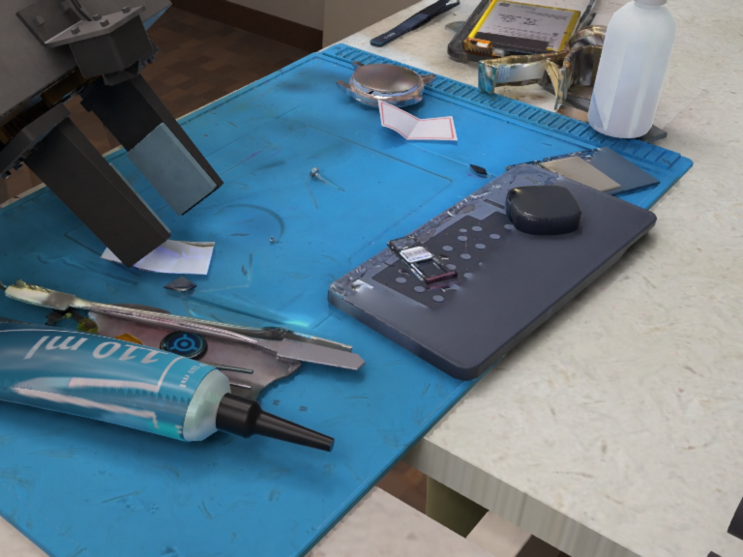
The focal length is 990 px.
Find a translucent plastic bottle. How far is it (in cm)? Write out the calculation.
Position in the image: (623, 54)
Endpoints: (615, 137), (648, 5)
Size in the image = sqrt((648 - 615)^2 + (137 - 5)^2) = 136 px
True size ≈ 7.2 cm
Depth = focal length * true size / size in the image = 990 * 7.2 / 136 = 52.4 cm
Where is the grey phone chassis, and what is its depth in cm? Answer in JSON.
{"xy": [455, 320], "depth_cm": 41.0}
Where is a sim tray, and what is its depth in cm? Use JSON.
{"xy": [413, 255], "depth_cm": 44.4}
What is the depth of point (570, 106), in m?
0.59
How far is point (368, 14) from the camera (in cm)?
218.9
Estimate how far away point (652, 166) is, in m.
0.53
